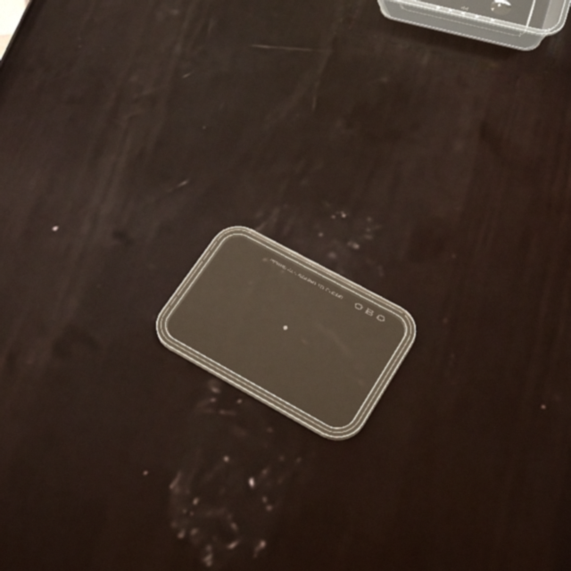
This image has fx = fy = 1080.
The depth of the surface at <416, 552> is 73.7 centimetres.
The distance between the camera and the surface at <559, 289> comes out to 82.5 centimetres.
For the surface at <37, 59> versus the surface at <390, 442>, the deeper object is the surface at <37, 59>.
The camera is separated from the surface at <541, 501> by 75.1 centimetres.
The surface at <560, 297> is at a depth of 82.2 centimetres.
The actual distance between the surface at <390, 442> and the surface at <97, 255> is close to 27.1 centimetres.
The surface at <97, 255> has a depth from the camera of 85.0 centimetres.
